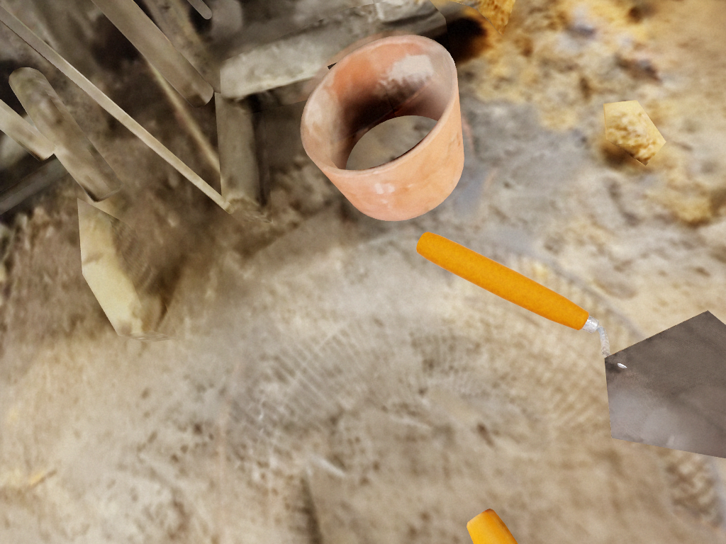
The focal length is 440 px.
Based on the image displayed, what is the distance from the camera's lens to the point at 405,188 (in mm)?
402

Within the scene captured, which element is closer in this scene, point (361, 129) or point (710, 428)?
point (710, 428)

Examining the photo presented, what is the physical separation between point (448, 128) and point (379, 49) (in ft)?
0.403

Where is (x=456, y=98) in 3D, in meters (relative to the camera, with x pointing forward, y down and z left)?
(0.360, -0.142, -0.076)

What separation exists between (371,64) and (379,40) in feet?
0.097

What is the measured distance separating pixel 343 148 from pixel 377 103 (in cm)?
6.3

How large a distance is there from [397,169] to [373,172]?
0.067 feet

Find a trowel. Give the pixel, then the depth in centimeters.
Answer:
(688, 394), 32.1 centimeters

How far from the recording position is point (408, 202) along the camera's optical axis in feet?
1.418

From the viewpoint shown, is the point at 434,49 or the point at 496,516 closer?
the point at 496,516

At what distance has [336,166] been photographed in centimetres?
49.4

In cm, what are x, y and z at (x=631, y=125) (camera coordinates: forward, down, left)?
(41.4, -13.8, -25.3)

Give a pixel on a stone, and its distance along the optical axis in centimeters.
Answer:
(646, 139), 40.7 centimeters

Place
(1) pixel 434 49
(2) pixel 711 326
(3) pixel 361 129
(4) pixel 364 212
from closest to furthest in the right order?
(2) pixel 711 326
(1) pixel 434 49
(4) pixel 364 212
(3) pixel 361 129

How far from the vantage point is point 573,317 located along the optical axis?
37.5 cm

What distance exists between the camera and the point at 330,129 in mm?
473

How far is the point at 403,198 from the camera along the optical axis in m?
0.422

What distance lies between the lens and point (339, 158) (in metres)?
0.505

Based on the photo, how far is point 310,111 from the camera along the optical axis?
1.409ft
